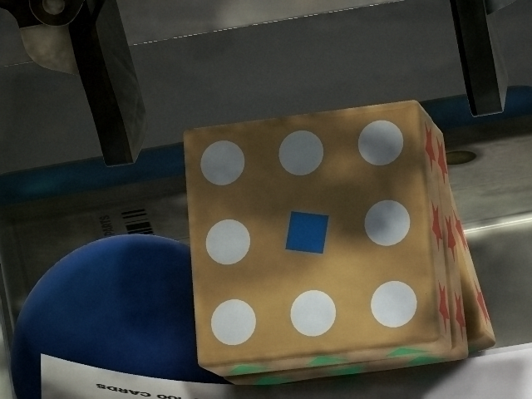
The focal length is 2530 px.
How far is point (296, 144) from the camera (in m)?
0.580
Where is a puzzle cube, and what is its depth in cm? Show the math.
Pixel: (375, 273)
Opposite edges: (315, 113), (349, 374)
Size in pixels = √((349 - 315)² + (374 - 113)²) = 263 px
Real size ≈ 6.2 cm
Distance from the camera = focal length × real size / size in pixels = 2530 × 6.2 / 263 = 59.6 cm
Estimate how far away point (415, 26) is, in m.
0.864
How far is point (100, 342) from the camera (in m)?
0.601
